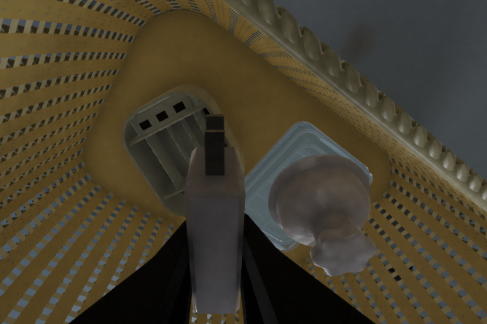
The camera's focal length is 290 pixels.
1. Could you tell me the width of the pinkish-white knob at (332, 203) (cm)?
5.3 centimetres
2. What's the pinkish-white plug charger at (219, 253)'s width (cm)?
1.8 centimetres
3. Whats the length of the pinkish-white plug charger at (219, 253)
Use cm.
7.3 centimetres
